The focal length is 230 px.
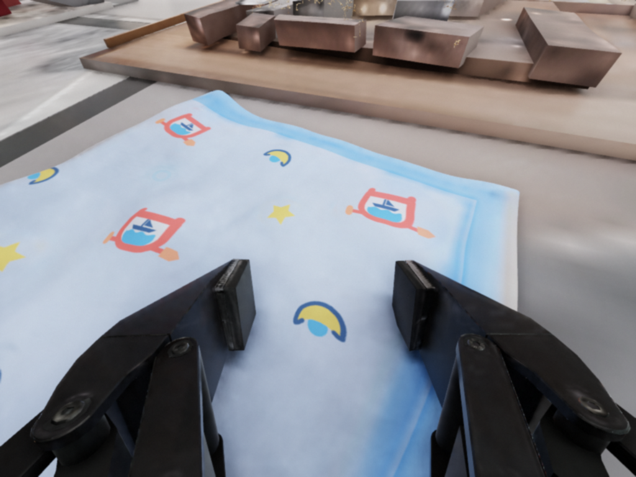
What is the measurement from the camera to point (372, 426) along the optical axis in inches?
2.97

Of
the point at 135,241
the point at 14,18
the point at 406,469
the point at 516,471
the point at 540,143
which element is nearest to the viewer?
the point at 516,471

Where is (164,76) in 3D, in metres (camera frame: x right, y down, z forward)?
(-0.164, -0.174, 0.248)

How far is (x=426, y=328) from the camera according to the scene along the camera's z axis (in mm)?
79

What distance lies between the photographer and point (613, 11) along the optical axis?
13.91 inches

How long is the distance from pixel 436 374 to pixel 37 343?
5.97 inches

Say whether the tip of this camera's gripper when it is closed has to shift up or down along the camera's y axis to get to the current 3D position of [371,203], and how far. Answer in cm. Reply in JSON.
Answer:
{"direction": "up", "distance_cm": 3.9}

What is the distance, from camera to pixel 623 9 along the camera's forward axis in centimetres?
34.9

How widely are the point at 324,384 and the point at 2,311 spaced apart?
143 mm

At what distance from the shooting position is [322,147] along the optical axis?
0.167m

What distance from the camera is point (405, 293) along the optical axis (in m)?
0.083

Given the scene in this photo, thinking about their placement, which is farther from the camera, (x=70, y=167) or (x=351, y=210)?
(x=70, y=167)

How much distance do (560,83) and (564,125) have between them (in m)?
0.070

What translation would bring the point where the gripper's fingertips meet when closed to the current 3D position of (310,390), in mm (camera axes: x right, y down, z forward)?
(-5, 35, -18)

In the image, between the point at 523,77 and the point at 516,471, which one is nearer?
the point at 516,471

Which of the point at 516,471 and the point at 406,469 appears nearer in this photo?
the point at 516,471

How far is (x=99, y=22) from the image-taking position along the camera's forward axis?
422 millimetres

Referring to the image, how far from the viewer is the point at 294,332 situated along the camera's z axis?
0.093 metres

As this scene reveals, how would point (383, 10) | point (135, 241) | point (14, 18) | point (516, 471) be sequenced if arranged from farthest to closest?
point (14, 18) → point (383, 10) → point (135, 241) → point (516, 471)

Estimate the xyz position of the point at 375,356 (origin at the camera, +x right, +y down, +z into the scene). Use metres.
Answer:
(0.022, 0.045, 0.088)

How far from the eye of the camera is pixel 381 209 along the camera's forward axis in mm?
130

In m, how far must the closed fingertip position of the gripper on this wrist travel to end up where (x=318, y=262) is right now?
0.016

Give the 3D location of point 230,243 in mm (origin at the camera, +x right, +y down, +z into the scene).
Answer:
(-46, 2, 120)

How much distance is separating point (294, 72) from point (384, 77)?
0.302 feet

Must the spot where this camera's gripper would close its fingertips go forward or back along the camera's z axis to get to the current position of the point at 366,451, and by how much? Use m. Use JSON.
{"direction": "back", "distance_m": 0.027}

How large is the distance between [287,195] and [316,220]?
0.027 m

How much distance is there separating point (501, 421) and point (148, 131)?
235mm
